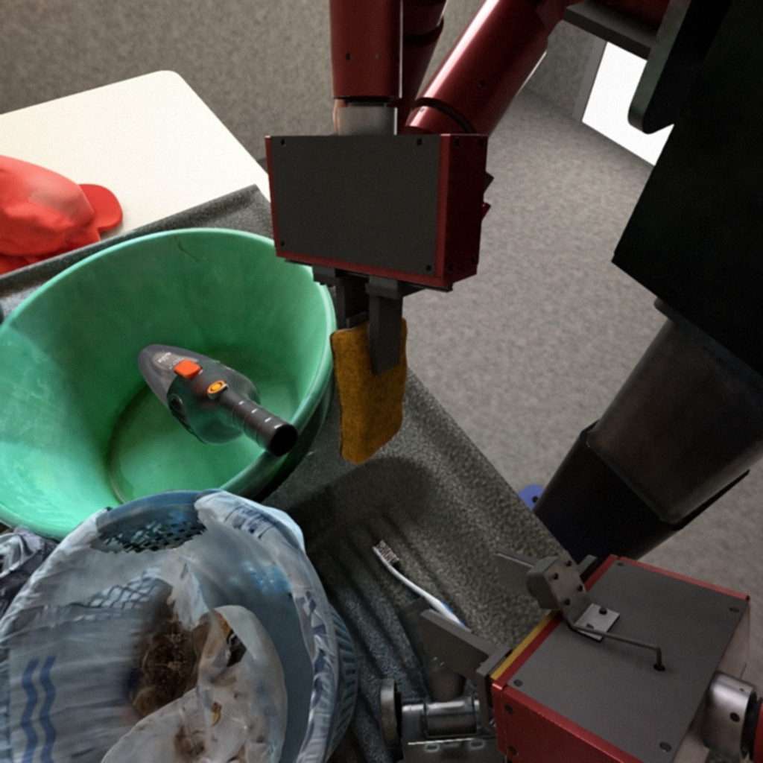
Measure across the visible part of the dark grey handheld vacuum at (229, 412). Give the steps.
Actual size ≈ 9.3 cm
Edges: (206, 443), (253, 382)
Size in the image = √((253 − 206)² + (443 − 382)²) = 77 px
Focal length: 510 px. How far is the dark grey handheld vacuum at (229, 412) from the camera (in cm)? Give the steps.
Depth = focal length × actual size / size in the image = 510 × 9.3 / 77 = 61.6 cm
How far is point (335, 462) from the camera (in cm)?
59.8
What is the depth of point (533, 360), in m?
1.74
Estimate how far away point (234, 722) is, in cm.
41.5
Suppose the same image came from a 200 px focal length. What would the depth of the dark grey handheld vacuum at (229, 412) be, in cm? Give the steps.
Depth = focal length × actual size / size in the image = 200 × 9.3 / 77 = 24.2 cm
